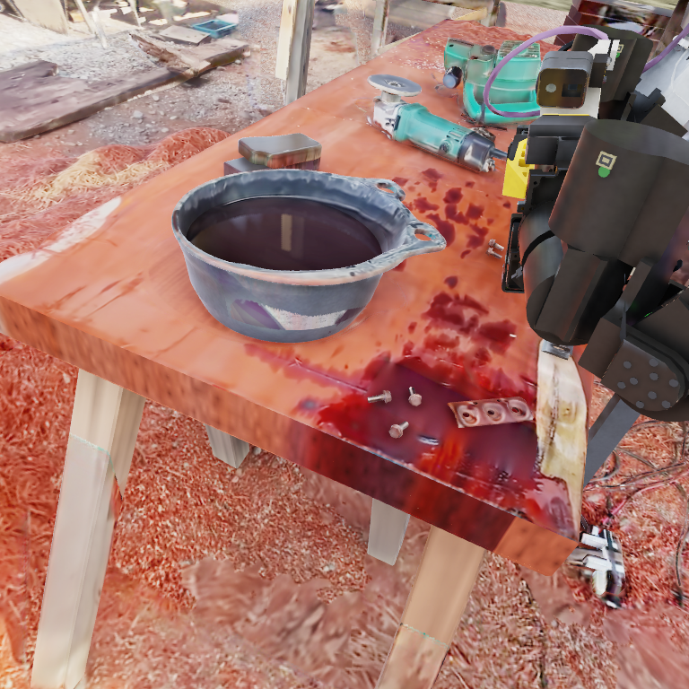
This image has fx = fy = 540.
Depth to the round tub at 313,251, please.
About 0.566 metres.

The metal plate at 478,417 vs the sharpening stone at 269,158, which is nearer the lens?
The metal plate.

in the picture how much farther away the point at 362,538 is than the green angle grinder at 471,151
About 0.321 metres.

